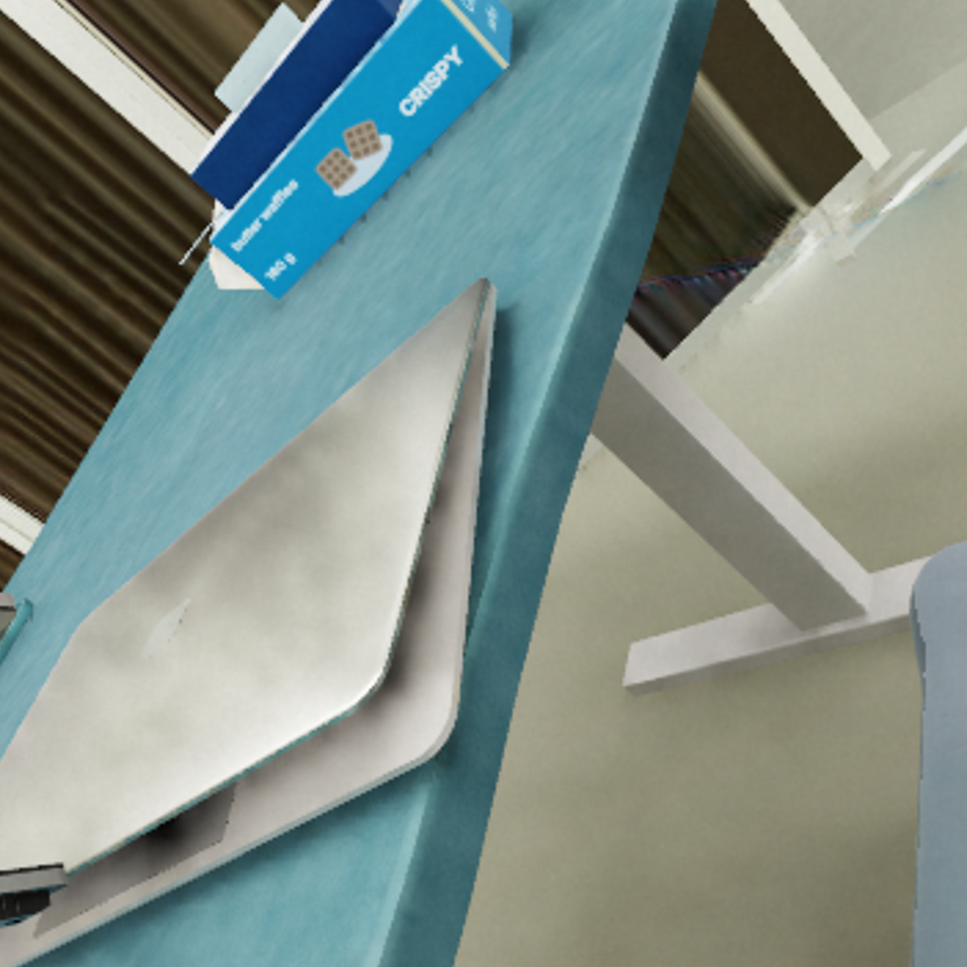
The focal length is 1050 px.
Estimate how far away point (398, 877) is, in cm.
24.4
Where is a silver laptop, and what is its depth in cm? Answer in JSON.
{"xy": [252, 618], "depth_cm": 33.2}
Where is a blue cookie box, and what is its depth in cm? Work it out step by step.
Location: (312, 196)
Endpoints: (320, 108), (398, 177)
Size in pixels = √((398 - 320)² + (177 - 108)²) = 104 px
Physical size ≈ 6.0 cm
Depth = focal length · physical size / size in pixels = 1050 · 6.0 / 104 = 60.6 cm
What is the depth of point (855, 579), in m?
1.096
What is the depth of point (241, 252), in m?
0.691
